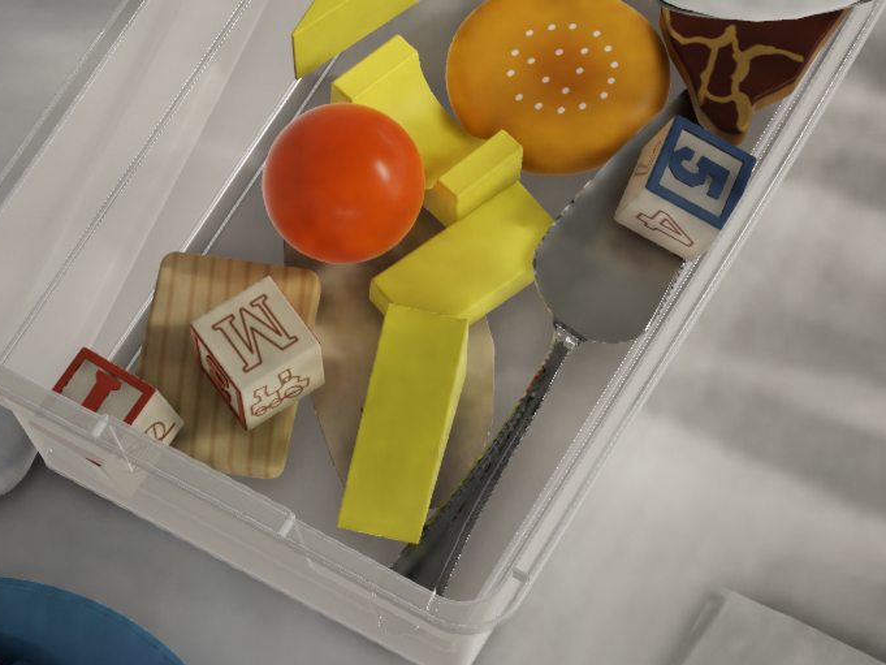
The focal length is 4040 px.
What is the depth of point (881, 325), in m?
1.301
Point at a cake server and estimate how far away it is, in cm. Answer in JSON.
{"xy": [579, 281], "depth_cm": 129.1}
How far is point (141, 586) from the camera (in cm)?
126.3
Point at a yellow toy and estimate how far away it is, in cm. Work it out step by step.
Position in the image: (385, 460)
Edges: (381, 536), (432, 312)
Span in pixels = √((432 − 381)² + (536 − 312)²) = 230 px
Physical span ≈ 7.2 cm
Depth = focal length × physical span / span in pixels = 4040 × 7.2 / 230 = 126.5 cm
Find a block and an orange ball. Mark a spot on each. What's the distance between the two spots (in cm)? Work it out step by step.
Block: at (271, 340), depth ≈ 125.0 cm
Orange ball: at (332, 190), depth ≈ 126.3 cm
Offset in the image plane ≈ 5.0 cm
Depth offset = 126.3 − 125.0 = 1.3 cm
Distance = √(offset in the image plane² + depth offset²) = √(5.0² + 1.3²) = 5.2 cm
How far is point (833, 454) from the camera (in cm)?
128.2
